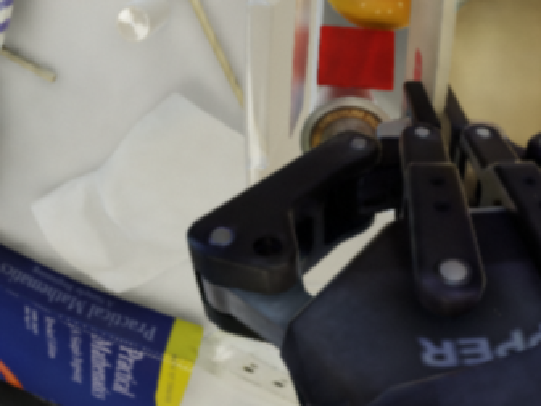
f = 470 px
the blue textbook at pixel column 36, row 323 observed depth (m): 0.379
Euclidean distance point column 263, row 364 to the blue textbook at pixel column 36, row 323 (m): 0.214
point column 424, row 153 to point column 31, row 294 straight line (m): 0.367
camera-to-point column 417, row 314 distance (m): 0.077
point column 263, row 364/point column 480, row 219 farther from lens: point column 263, row 364
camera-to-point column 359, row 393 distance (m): 0.066
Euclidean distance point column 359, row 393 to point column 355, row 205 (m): 0.067
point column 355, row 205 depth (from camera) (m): 0.126
